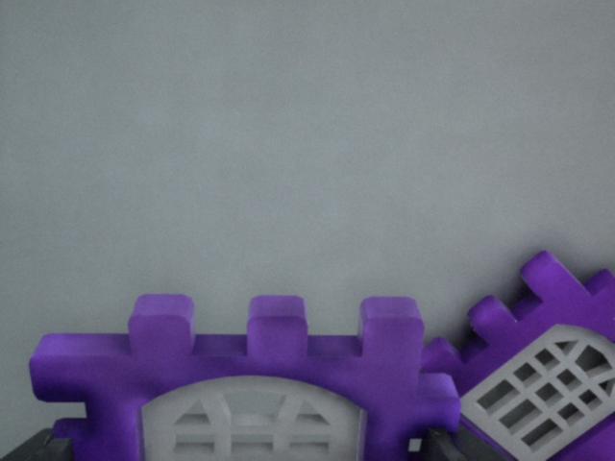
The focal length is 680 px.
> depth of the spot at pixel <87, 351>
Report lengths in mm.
82mm
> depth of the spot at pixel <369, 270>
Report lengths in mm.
132mm
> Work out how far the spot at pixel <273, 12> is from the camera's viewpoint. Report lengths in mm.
110mm
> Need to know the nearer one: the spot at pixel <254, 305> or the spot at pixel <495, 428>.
the spot at pixel <254, 305>
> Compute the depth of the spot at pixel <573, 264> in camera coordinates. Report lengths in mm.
133mm
